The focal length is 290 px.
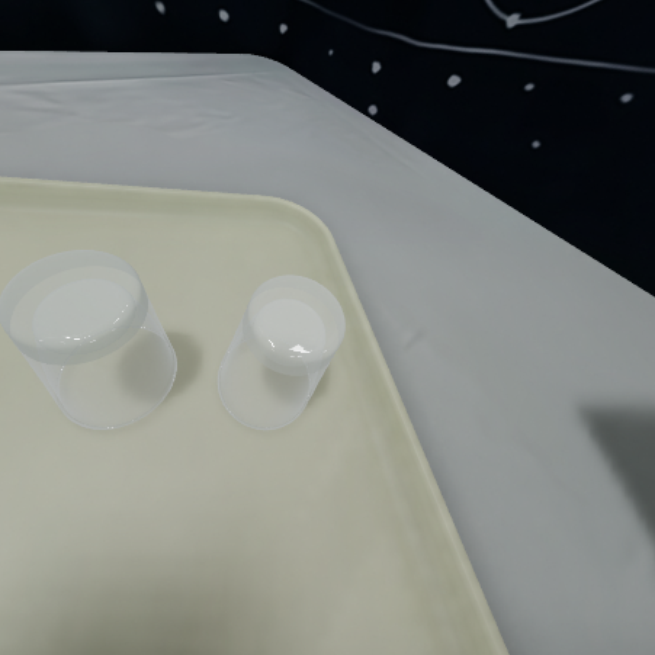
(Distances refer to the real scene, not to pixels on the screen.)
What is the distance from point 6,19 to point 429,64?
331 millimetres

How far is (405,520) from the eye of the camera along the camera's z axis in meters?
0.102

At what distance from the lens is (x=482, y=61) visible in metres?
0.221

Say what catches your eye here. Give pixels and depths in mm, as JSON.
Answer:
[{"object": "clear shot glass", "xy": [259, 365], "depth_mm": 66}]

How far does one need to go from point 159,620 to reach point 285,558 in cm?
3.0

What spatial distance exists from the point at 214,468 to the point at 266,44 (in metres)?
0.409

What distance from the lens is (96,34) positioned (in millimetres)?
164

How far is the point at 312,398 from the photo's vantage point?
108 millimetres

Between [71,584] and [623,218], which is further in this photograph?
[623,218]

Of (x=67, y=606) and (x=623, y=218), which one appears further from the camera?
(x=623, y=218)

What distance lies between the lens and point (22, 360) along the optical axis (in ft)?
0.246

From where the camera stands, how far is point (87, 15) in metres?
0.153

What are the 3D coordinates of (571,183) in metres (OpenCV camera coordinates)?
(0.185, -0.124, 0.246)

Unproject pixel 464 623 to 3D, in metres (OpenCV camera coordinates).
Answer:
(0.029, 0.070, 0.093)

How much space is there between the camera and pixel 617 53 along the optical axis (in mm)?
195

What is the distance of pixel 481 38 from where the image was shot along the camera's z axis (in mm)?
212

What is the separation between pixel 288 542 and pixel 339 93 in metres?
0.374
